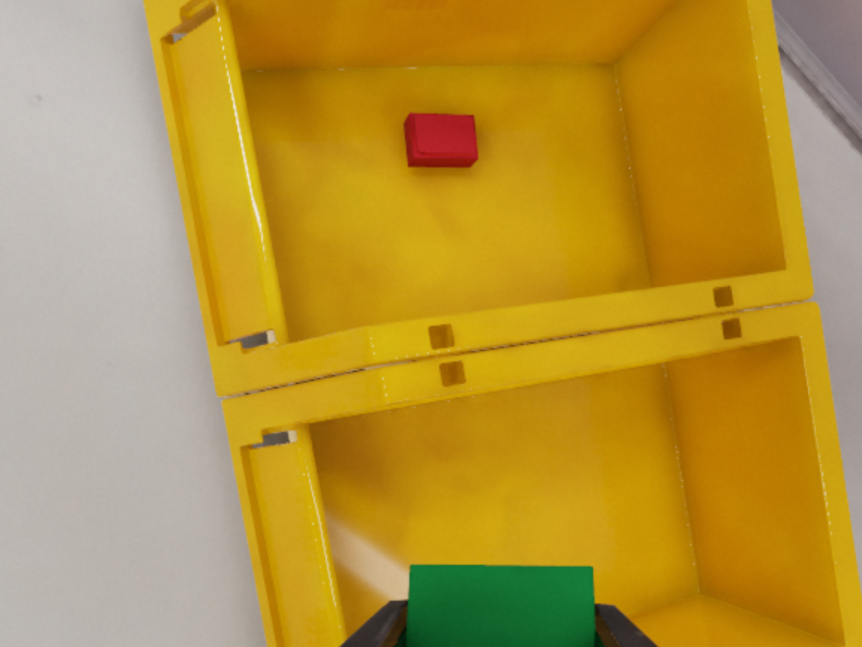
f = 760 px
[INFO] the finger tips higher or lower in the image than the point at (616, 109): lower
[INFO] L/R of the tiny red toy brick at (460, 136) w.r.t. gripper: left
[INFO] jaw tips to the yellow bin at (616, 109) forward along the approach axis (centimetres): 22.4
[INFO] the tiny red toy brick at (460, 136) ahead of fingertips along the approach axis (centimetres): 18.2
